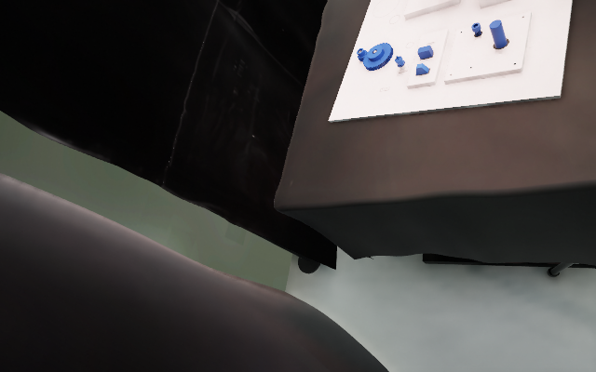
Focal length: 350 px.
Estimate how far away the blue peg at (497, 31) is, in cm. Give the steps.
Physical size ≈ 4.4 cm
Edge pixels: (494, 20), (502, 47)
Apparent size = √((502 - 494)² + (47 - 20)²) = 28 px
Distance = focal length · physical size / apparent size = 350 · 4.4 / 28 = 55.0 cm
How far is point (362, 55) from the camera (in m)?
0.72
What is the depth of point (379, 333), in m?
1.22
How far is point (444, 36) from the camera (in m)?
0.62
